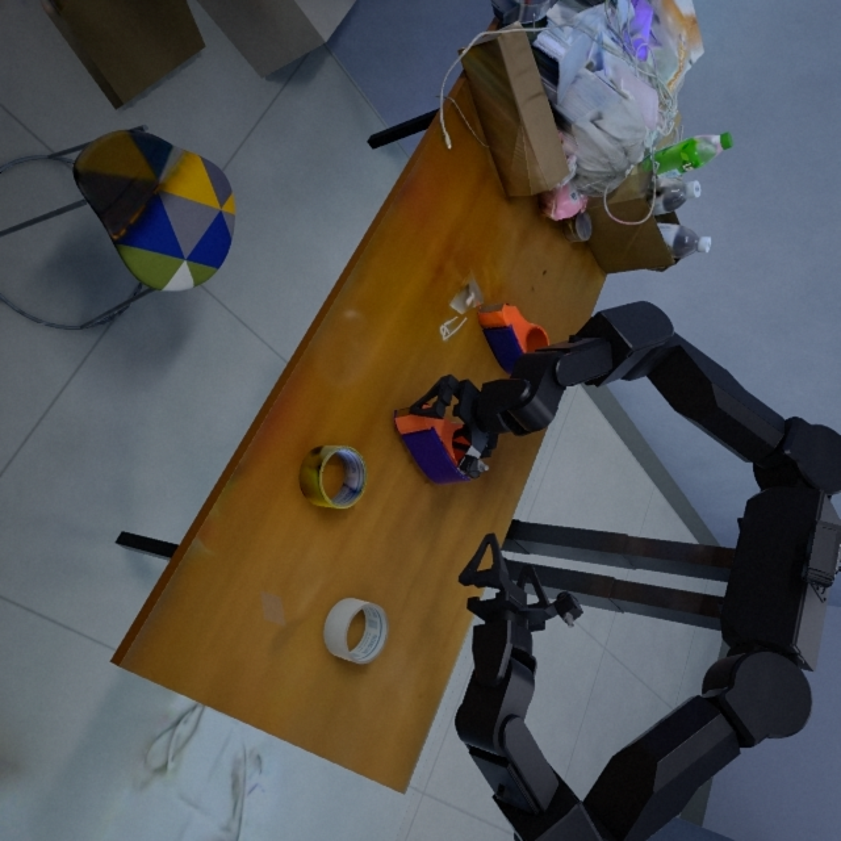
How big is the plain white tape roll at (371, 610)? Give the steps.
Physical size ≈ 9.6 cm
Edge pixels: (325, 620), (386, 640)
Size in the image = √((386 - 325)² + (640 - 620)²) = 64 px
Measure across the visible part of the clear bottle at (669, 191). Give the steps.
Physical size ≈ 6.4 cm
Edge pixels: (669, 177), (669, 212)
Size in the image = 212 - 177 = 35 px
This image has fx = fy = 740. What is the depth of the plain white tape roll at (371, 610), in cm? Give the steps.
Depth = focal length × physical size / size in the image = 740 × 9.6 / 64 = 111.0 cm
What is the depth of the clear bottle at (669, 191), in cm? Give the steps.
Depth = focal length × physical size / size in the image = 740 × 6.4 / 35 = 135.3 cm
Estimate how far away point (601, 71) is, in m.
1.38
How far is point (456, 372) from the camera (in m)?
1.26
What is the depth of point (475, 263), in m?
1.30
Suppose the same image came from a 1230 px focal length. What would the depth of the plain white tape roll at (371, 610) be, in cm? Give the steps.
Depth = focal length × physical size / size in the image = 1230 × 9.6 / 64 = 184.5 cm
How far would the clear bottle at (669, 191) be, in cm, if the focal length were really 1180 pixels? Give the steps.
Depth = focal length × physical size / size in the image = 1180 × 6.4 / 35 = 215.8 cm
